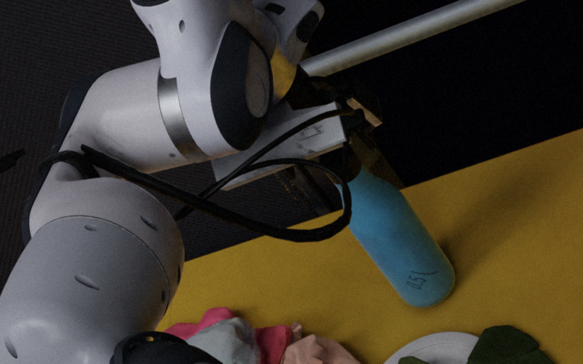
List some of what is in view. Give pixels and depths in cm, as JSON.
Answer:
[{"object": "light blue bottle", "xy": [401, 240], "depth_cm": 161.5}]

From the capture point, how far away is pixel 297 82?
4.574ft

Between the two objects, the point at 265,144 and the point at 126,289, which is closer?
the point at 126,289

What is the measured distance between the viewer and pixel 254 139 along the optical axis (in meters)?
1.27

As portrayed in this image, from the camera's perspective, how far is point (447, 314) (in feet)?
5.55

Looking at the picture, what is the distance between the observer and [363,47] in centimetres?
177.2

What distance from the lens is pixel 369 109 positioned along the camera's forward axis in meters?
1.45

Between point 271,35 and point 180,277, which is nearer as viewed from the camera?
point 180,277

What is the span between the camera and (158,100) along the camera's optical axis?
1246 mm

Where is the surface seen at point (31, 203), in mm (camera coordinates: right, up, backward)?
(-203, -17, -1158)

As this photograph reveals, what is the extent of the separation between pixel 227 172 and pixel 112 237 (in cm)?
34.8

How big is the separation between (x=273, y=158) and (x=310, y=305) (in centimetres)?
47.8

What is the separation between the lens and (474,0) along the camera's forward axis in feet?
5.66

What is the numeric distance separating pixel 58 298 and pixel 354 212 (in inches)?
25.52

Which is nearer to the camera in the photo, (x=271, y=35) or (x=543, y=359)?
(x=271, y=35)

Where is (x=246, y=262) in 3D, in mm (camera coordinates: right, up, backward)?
(-58, -102, -1894)

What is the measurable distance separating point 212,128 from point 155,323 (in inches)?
9.50

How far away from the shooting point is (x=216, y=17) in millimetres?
1260
